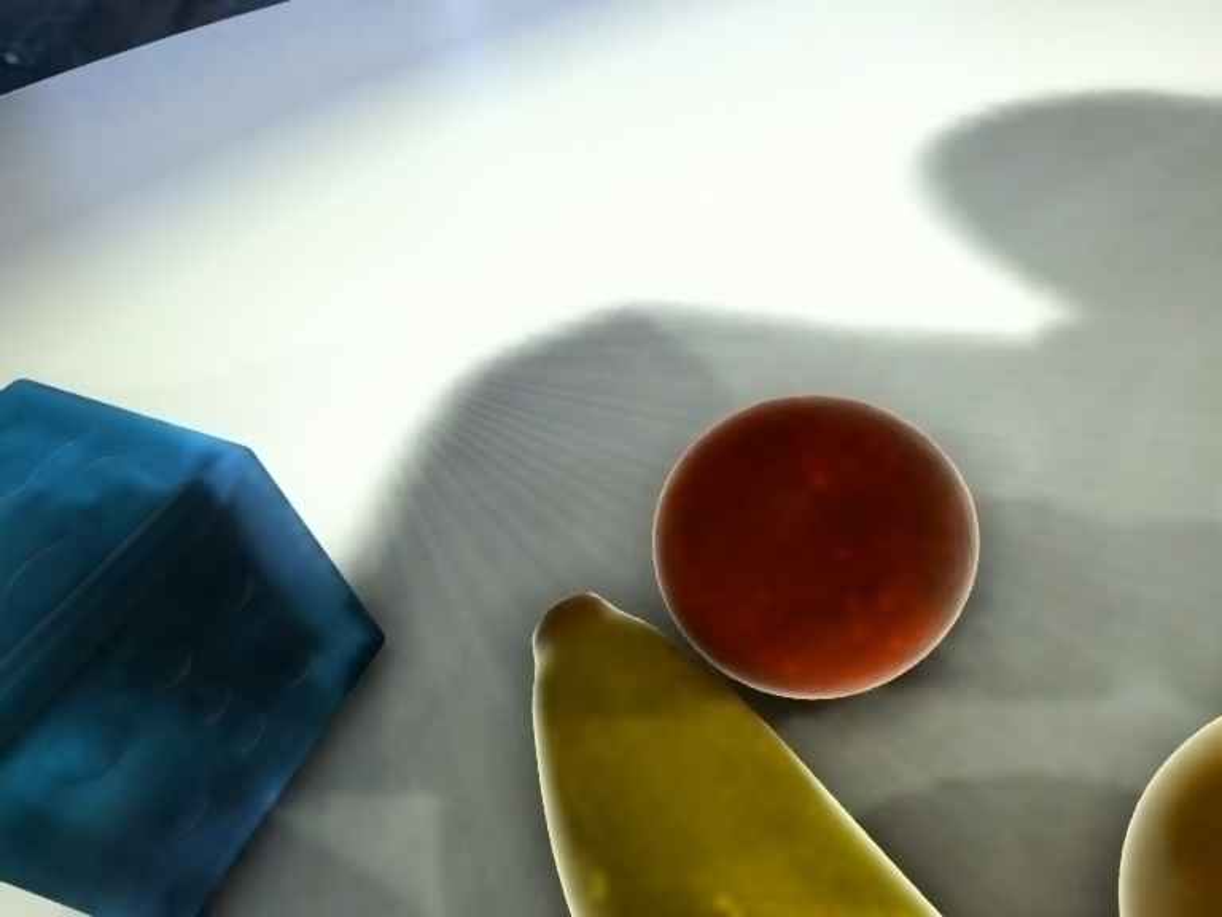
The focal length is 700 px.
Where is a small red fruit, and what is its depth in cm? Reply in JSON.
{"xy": [825, 556], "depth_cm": 9.1}
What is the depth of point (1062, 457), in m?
0.138
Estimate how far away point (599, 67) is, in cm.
32.0
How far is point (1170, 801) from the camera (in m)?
0.069
